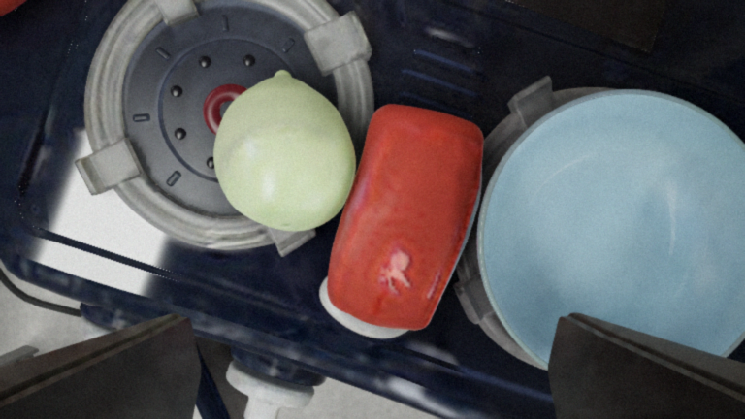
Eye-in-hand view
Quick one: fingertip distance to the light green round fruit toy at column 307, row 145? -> About 0.086 m straight-line.
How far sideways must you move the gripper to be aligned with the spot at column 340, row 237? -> Looks like 0.008 m to the left.
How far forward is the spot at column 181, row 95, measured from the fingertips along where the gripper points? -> Still 0.116 m.
